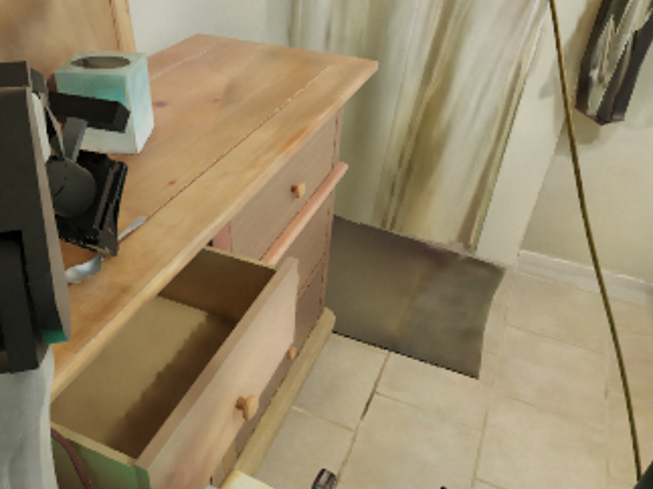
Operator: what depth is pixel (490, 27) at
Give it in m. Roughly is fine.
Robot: It's about 1.9 meters away.
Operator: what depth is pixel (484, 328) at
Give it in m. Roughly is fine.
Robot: It's about 1.9 meters away.
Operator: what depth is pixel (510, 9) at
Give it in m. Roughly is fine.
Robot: It's about 1.8 meters away.
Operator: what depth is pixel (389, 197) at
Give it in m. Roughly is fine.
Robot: It's about 2.3 meters away.
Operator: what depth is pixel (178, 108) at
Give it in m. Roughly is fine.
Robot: It's about 1.1 meters away.
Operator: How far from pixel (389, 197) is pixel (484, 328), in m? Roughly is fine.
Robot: I get 0.6 meters.
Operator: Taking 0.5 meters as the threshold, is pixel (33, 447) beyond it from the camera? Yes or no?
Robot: no
